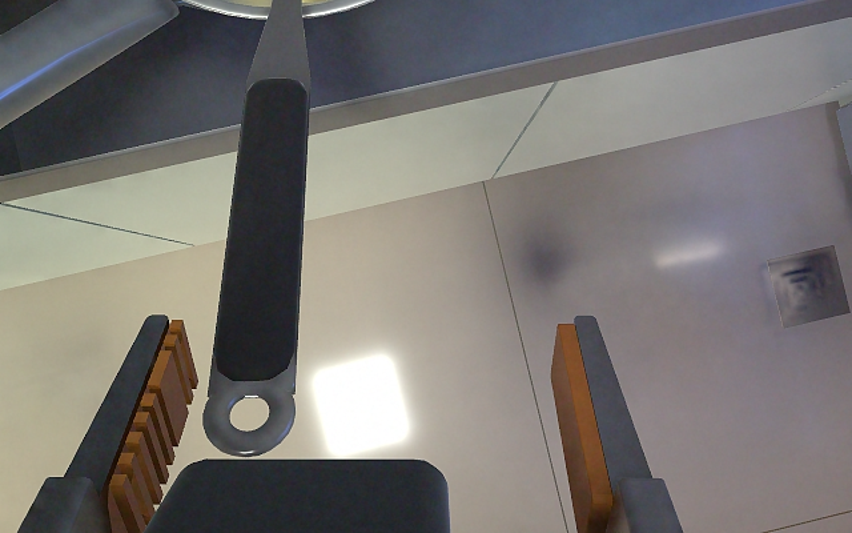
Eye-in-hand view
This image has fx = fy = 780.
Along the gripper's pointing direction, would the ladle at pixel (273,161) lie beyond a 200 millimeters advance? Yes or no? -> No.
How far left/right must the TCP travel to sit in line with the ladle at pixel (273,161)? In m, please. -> 0.03 meters to the left.
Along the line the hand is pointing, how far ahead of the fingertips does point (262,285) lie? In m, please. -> 0.05 meters.
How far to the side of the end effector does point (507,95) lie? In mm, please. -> 68 millimeters to the right.
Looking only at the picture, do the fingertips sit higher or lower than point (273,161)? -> Lower.
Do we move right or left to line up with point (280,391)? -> Left.
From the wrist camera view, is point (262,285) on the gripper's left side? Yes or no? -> Yes.
